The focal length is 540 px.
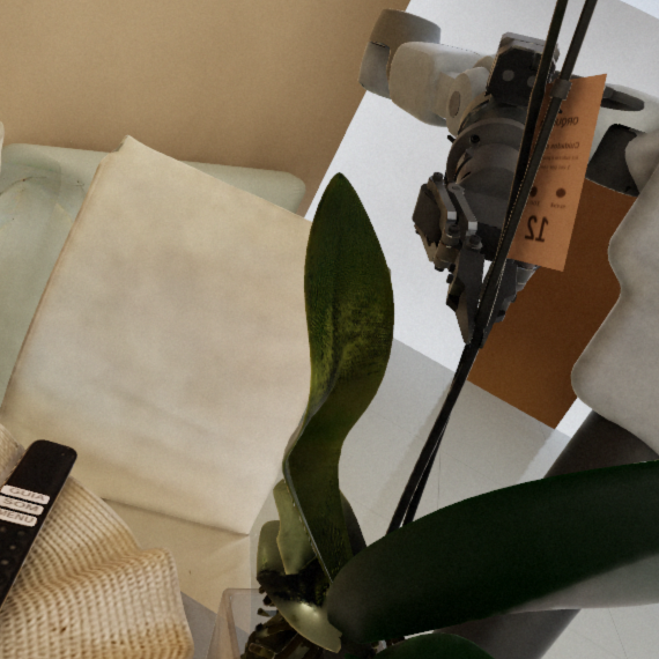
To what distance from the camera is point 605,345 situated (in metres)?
0.662

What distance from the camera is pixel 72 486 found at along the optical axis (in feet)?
1.513

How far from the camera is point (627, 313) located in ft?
2.124

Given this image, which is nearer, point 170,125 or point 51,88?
point 51,88

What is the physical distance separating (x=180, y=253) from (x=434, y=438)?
653mm

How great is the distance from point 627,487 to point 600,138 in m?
0.686

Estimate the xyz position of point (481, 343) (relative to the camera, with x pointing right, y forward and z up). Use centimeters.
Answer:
(7.2, 25.4, -0.7)

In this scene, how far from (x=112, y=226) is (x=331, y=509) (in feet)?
2.137

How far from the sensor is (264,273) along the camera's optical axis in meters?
0.889

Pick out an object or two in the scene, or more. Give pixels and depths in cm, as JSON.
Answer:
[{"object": "potted orchid", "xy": [576, 530], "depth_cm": 13.7}]

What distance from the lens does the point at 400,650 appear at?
0.850ft

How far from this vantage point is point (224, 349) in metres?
0.880

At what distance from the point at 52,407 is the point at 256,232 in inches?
15.98

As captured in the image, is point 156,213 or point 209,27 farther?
point 209,27

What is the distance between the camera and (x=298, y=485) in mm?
295

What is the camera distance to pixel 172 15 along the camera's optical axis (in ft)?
4.555

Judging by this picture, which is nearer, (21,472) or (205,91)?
(21,472)

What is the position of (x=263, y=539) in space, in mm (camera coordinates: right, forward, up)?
(-36, 304, -114)
